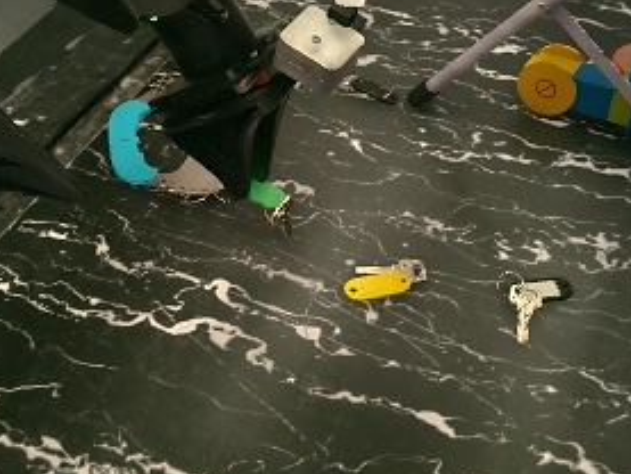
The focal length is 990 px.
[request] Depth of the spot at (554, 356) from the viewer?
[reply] 27.4 in
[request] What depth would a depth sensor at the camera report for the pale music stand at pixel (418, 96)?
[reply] 35.4 in
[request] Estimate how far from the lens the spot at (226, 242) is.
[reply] 29.9 in
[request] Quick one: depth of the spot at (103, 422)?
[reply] 24.6 in
